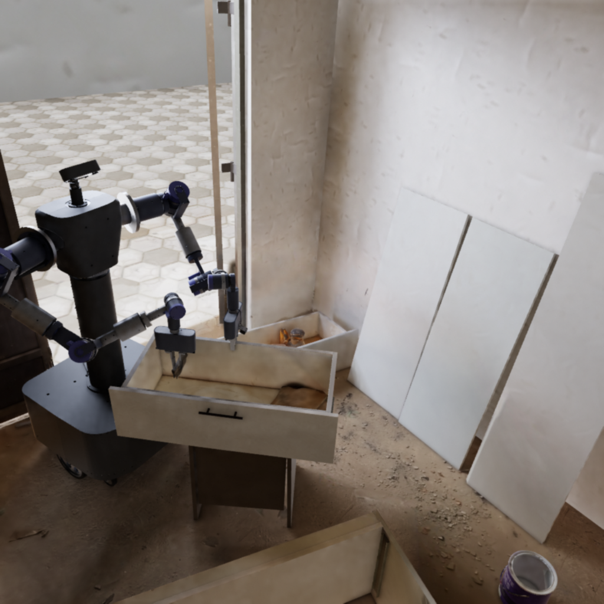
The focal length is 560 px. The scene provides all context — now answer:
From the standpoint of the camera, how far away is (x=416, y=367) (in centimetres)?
295.0

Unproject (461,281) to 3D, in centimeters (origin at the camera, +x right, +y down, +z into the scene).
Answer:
(75.7, -9.9, 267.2)

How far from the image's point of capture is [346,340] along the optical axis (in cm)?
334.6

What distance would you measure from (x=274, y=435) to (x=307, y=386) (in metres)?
0.38

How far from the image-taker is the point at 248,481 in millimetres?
2349

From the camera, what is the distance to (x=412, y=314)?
9.585ft

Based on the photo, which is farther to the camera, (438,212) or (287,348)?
(438,212)

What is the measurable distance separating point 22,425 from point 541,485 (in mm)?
2512

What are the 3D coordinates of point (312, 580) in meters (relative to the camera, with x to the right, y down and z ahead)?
(0.037, 0.995, 2.011)

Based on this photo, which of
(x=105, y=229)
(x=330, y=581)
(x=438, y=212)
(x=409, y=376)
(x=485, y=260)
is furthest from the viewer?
(x=409, y=376)

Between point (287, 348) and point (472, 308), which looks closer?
point (287, 348)

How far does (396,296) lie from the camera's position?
2.99m

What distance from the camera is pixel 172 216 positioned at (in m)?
2.53

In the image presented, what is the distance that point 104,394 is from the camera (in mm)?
2553

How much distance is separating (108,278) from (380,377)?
157.2 cm

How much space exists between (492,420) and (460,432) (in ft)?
0.76

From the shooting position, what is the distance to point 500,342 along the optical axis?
254.8 centimetres
